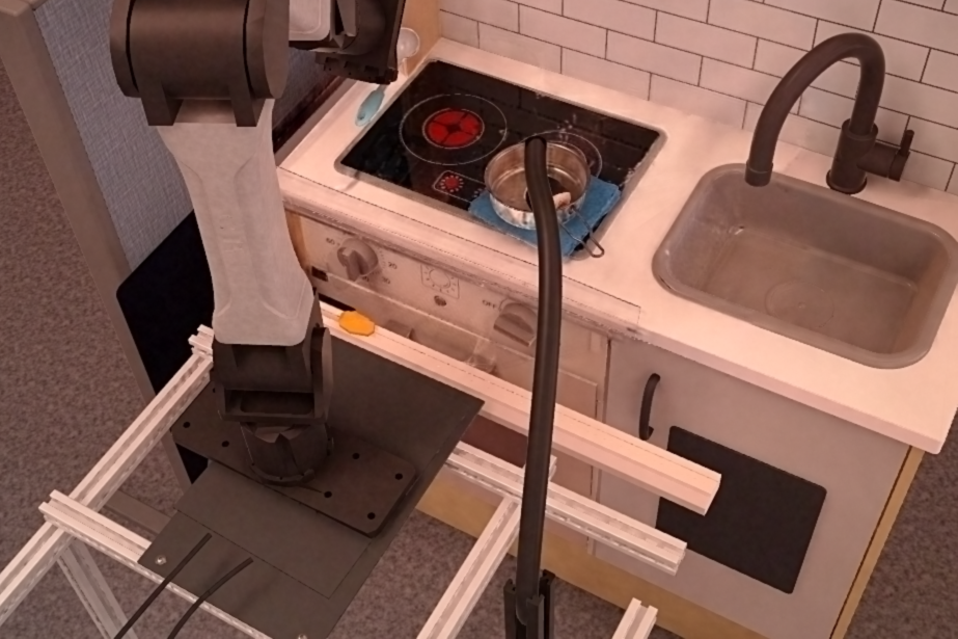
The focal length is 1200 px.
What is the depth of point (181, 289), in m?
1.26
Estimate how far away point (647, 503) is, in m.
1.25
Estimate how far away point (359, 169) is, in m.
1.19
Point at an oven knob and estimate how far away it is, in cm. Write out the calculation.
Pixel: (365, 258)
Endpoints: (347, 237), (366, 275)
Size in pixels = sqrt((366 - 347)**2 + (275 - 237)**2) = 42 px
Physical size ~ 4.2 cm
Depth = focal length * physical size / size in pixels = 1200 * 4.2 / 42 = 120.0 cm
